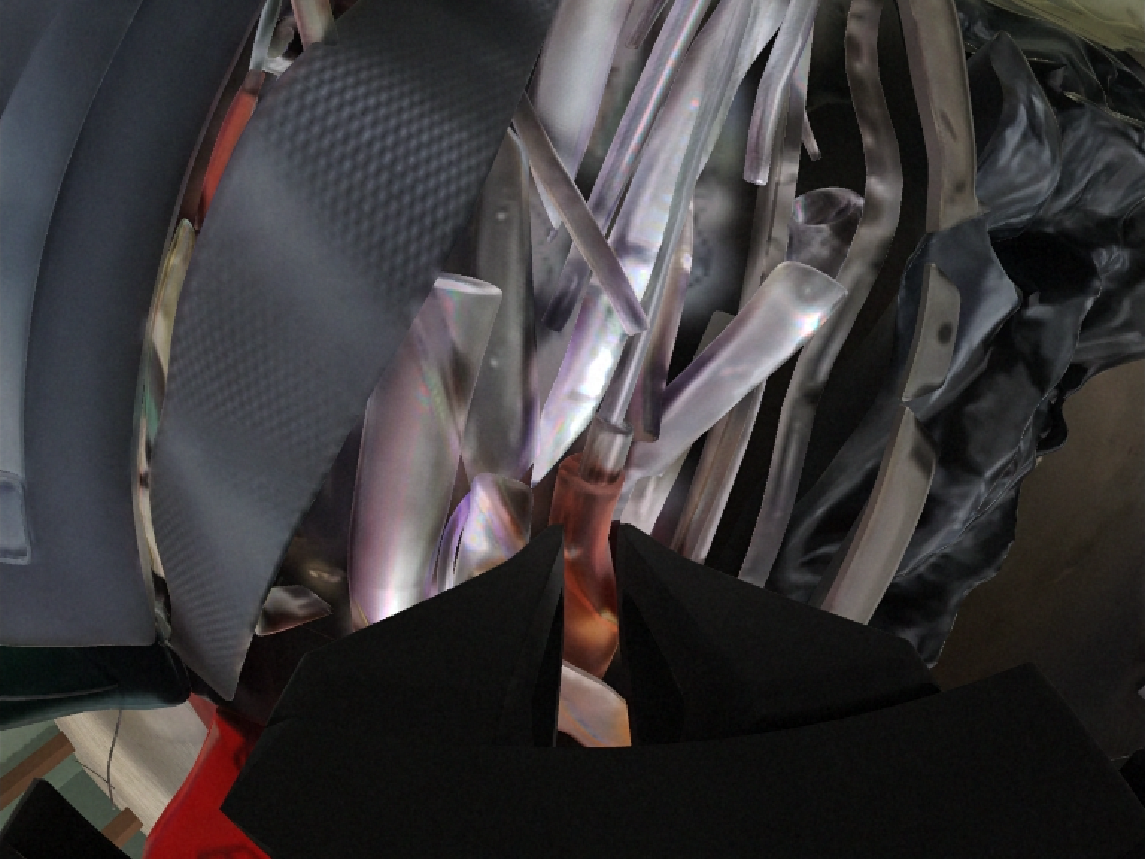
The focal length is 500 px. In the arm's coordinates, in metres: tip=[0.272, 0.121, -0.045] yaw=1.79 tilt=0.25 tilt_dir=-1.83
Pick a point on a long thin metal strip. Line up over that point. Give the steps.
Long thin metal strip: at (570, 214)
Where the gripper would land: (599, 527)
Gap right in the picture ≈ -0.006 m
Gap up in the picture ≈ 0.073 m
Picture right, in the arm's axes = (cos(yaw), sin(yaw)) = (cos(1.79), sin(1.79)) = (-0.217, 0.976)
Picture up, in the arm's axes = (-sin(yaw), cos(yaw)) = (-0.976, -0.217)
Move = gap right × picture right + gap up × picture up = -0.006 × (-0.217, 0.976) + 0.073 × (-0.976, -0.217) = (-0.070, -0.022) m
Target = tip + move = (0.272, 0.121) + (-0.070, -0.022) = (0.202, 0.099) m
Length of the move = √((-0.070)² + (-0.022)²) = 0.073 m
Lined up already (within 0.02 m)? 0.073 ≥ 0.02, so no
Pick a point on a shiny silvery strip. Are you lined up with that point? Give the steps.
Shiny silvery strip: at (635, 258)
Where the gripper would land: (599, 527)
Gap right in the picture ≈ 0.008 m
Gap up in the picture ≈ 0.063 m
Picture right, in the arm's axes = (cos(yaw), sin(yaw)) = (cos(1.79), sin(1.79)) = (-0.217, 0.976)
Picture up, in the arm's axes = (-sin(yaw), cos(yaw)) = (-0.976, -0.217)
Move = gap right × picture right + gap up × picture up = 0.008 × (-0.217, 0.976) + 0.063 × (-0.976, -0.217) = (-0.063, -0.006) m
Target = tip + move = (0.272, 0.121) + (-0.063, -0.006) = (0.209, 0.115) m
Length of the move = √((-0.063)² + (-0.006)²) = 0.063 m
Lined up (within 0.02 m)? 0.063 ≥ 0.02, so no
